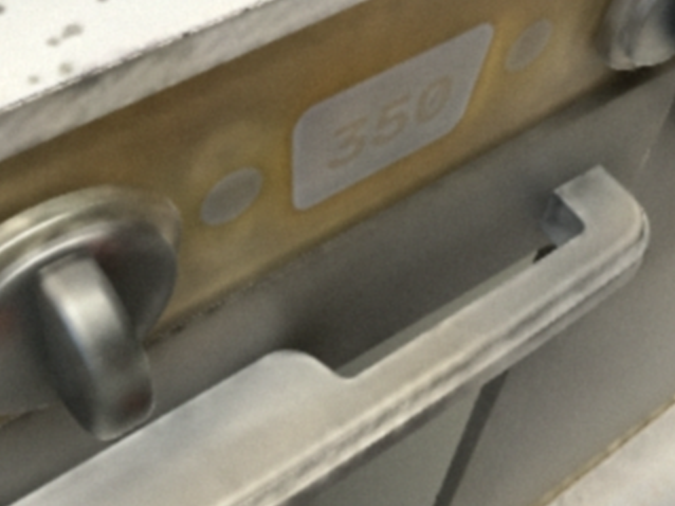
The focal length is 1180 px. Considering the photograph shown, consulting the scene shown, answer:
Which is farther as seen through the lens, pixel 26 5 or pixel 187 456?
pixel 187 456

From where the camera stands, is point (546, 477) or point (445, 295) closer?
point (445, 295)

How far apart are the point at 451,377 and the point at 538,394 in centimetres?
25.4

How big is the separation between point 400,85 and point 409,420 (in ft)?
0.315

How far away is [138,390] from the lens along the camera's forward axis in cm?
21.4

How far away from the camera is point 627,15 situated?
0.302 meters

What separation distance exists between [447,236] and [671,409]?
56.1cm

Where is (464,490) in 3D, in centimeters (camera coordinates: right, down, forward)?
(6.2, 11.5, 57.0)

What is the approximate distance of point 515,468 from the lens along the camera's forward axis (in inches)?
25.51

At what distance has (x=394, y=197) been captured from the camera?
12.21 inches

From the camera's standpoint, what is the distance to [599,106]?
0.347m

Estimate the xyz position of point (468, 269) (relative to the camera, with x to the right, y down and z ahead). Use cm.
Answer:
(4.2, 0.5, 37.1)

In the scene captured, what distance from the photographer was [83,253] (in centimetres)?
21.1

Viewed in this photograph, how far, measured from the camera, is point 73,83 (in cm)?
19.5

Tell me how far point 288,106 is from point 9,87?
2.78 inches

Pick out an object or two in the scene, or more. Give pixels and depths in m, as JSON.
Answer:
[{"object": "oven knob", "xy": [43, 324], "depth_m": 0.218}]

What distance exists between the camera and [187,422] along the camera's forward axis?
0.306 m

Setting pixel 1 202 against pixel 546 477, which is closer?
pixel 1 202
